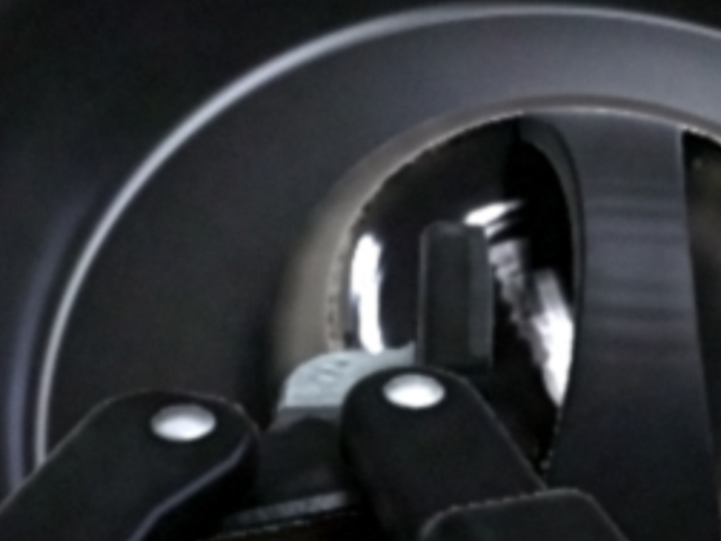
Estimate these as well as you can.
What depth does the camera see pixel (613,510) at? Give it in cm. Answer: 17.7 centimeters
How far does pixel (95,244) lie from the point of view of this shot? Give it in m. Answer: 0.231 meters
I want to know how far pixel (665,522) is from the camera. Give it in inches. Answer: 7.0 inches
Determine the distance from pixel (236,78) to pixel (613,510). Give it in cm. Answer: 10.8 centimeters
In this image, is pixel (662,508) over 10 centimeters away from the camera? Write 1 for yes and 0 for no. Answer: 1
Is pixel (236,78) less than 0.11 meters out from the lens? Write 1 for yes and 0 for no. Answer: 0
